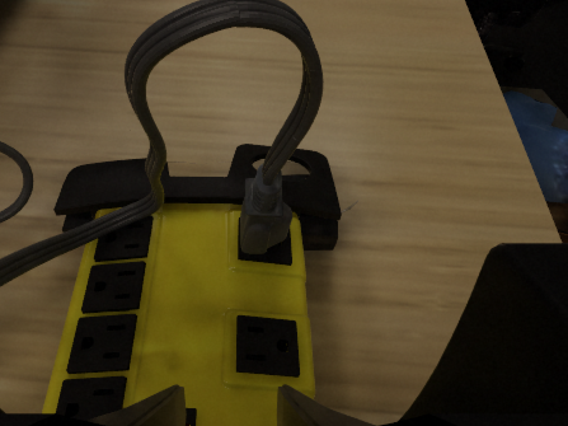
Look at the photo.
The approach-axis offset between the TCP and pixel (334, 310) is 128 millimeters.
Pointing the fingers straight at the grey cable at (226, 8) calls for a shift of 1 millimeter left and 90 millimeters up.
Measured sideways from the fingers, the position of pixel (270, 181) is 14 millimeters right.
